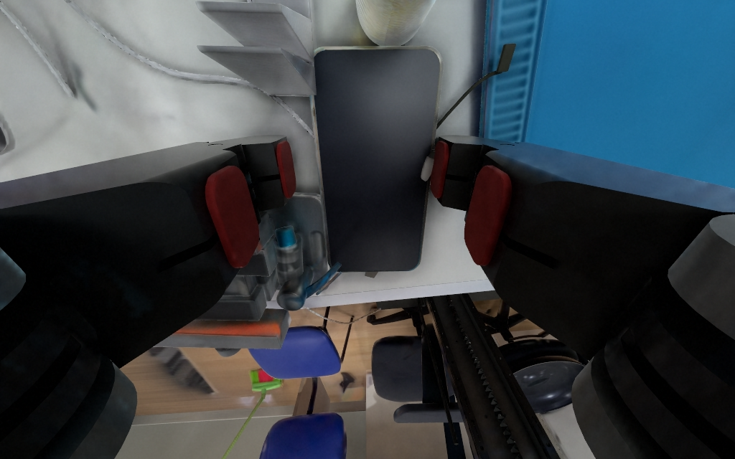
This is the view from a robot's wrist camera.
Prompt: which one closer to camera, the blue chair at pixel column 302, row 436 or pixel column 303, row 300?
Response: Pixel column 303, row 300

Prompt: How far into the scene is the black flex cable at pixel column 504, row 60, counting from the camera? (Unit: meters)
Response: 0.116 meters

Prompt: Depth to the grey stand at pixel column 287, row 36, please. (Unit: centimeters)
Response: 10.0 centimeters

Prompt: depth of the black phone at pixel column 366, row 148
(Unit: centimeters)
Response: 15.2 centimeters

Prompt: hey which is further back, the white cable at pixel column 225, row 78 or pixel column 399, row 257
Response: Pixel column 399, row 257

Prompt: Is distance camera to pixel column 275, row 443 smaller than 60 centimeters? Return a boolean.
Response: False

